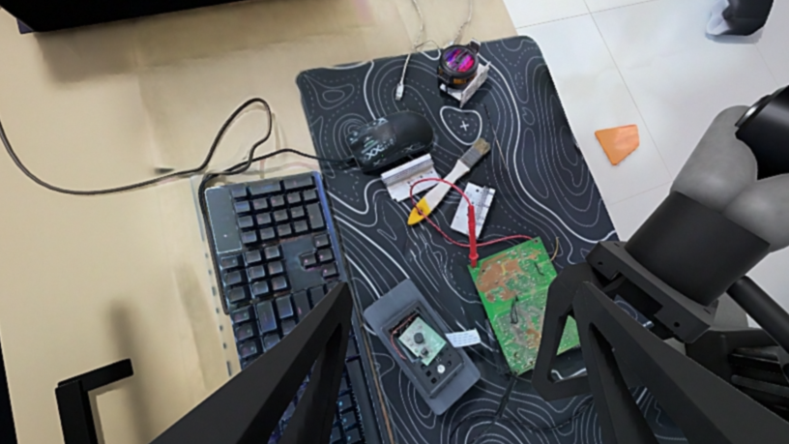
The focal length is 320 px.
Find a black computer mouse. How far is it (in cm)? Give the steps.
Location: (412, 126)
Opposite edges: (352, 153), (429, 122)
Size in pixels = √((429 − 352)² + (153 − 122)²) = 83 px
True size ≈ 12.0 cm
Depth = focal length × true size ÷ size in pixels = 320 × 12.0 ÷ 83 = 46.3 cm
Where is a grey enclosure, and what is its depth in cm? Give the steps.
Location: (383, 312)
Opposite edges: (393, 287), (468, 389)
Size in pixels = √((468 − 393)² + (389 − 287)²) = 127 px
True size ≈ 15.1 cm
Depth = focal length × true size ÷ size in pixels = 320 × 15.1 ÷ 127 = 38.0 cm
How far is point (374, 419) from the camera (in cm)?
38.0
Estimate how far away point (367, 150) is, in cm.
43.7
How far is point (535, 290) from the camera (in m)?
0.421
